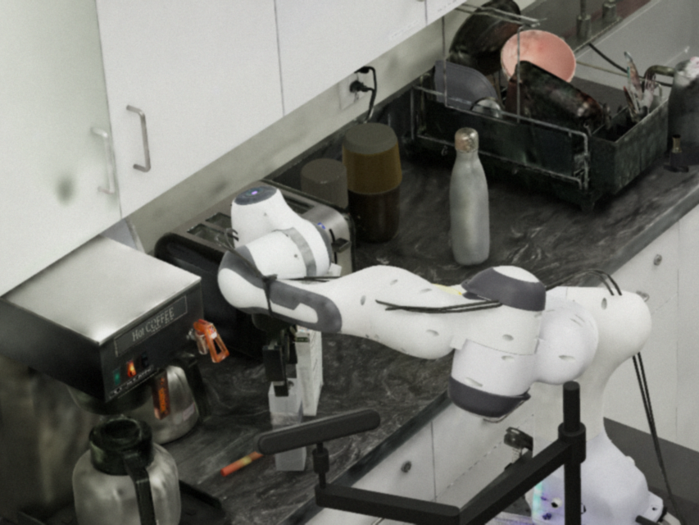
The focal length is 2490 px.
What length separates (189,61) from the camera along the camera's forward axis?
152.54 inches

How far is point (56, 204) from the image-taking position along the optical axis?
146.43 inches

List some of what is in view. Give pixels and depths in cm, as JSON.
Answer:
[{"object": "cupboard", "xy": [224, 58], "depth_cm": 394.2}, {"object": "cutlery holder", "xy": [606, 166], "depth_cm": 462.1}, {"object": "black dish rack", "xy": [542, 148], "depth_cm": 468.0}]

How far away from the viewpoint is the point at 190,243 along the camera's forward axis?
4.307 m

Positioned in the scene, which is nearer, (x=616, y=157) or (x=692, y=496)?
(x=692, y=496)

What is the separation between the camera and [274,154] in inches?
183.96

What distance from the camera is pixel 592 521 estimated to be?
3926mm

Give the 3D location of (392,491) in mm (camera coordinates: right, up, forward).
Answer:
(72, -385, 4181)

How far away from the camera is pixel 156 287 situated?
369.2 cm

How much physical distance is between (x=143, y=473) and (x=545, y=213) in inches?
48.33

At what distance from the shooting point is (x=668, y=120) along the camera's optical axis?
484.4 cm

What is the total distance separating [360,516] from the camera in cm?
412.2

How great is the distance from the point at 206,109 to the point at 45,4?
17.32 inches

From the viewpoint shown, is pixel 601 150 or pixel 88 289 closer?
pixel 88 289

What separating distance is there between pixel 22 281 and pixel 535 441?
855mm

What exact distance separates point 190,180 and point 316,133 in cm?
36.5

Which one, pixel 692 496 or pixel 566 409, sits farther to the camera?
pixel 692 496

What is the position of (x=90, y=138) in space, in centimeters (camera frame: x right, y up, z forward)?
(-38.8, 18.6, 373.8)
